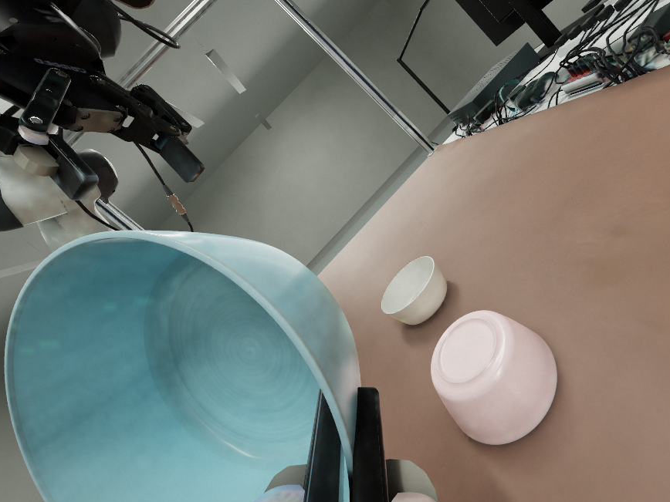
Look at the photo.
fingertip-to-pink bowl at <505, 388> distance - 8.4 inches.
